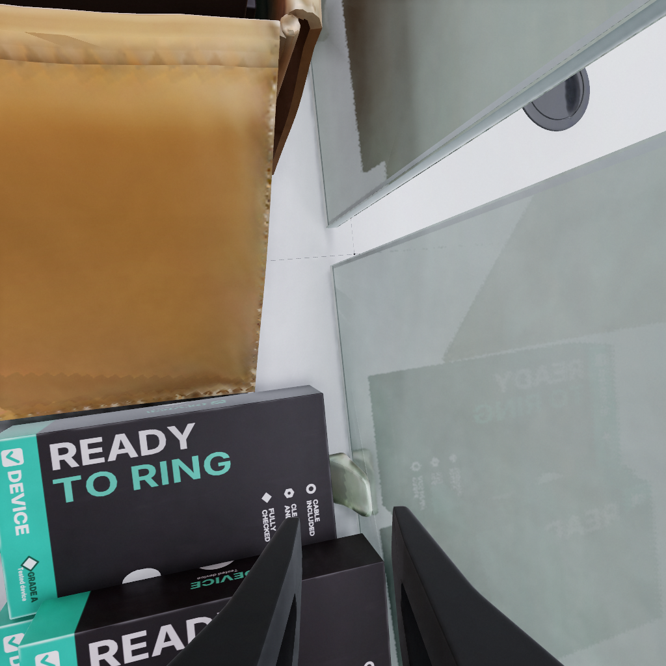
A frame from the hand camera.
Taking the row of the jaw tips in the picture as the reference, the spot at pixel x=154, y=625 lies below it.
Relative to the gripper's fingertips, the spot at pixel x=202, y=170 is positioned 50 mm to the left, 72 mm up and 96 mm forward.
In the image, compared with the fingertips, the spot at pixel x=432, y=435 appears higher.
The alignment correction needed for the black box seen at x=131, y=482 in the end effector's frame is 126 mm to the left and 110 mm down.
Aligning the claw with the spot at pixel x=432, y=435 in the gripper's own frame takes 43 mm to the right and 45 mm down.
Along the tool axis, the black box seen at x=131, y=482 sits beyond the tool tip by 149 mm.
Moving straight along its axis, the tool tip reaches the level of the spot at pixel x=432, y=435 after 104 mm.
